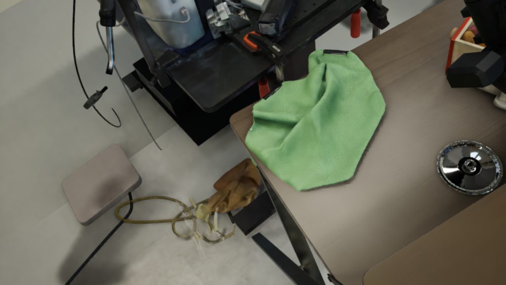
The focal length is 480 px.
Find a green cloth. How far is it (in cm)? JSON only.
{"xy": [338, 100], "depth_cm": 86.6}
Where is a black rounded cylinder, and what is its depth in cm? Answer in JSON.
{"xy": [269, 8], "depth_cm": 89.6}
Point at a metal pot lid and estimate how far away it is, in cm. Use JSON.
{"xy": [455, 169], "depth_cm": 76.8}
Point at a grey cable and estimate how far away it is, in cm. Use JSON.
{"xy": [138, 13], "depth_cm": 90.3}
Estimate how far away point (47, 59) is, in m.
2.075
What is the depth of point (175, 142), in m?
1.750
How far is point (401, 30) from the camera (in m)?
0.946
